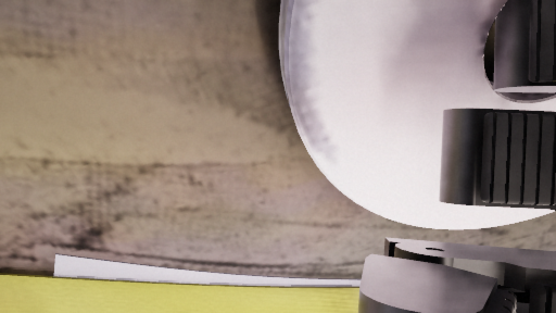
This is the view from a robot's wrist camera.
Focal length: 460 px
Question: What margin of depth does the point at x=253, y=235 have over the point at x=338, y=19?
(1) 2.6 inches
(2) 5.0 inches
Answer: (1)

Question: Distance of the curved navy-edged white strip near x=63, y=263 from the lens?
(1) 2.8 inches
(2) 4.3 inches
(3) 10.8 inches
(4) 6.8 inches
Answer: (4)

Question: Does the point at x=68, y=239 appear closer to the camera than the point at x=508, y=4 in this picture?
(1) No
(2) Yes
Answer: (1)

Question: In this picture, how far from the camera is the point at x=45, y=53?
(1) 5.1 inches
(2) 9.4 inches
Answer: (1)

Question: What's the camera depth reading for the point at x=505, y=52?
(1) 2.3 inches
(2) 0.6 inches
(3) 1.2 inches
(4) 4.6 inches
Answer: (4)

